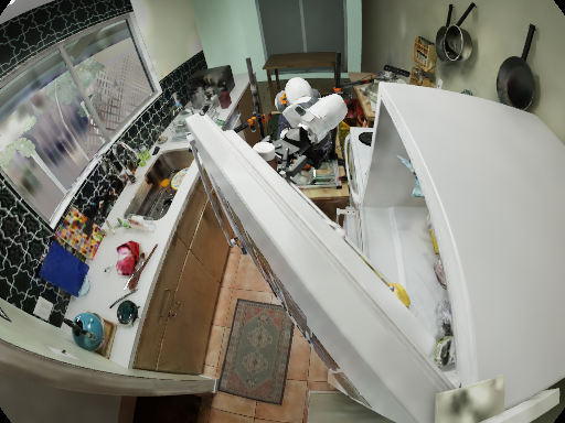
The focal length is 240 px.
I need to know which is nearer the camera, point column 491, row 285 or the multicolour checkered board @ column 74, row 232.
Point column 491, row 285.
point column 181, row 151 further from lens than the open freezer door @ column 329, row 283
Yes.
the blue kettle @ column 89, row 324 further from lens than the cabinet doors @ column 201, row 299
No.
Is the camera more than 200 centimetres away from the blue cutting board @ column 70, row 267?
No.
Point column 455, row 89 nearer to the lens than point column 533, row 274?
No.
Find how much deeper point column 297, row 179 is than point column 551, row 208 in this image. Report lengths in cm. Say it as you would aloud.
One hundred thirty-three centimetres.
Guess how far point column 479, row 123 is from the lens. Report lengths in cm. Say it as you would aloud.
Forty-one centimetres.
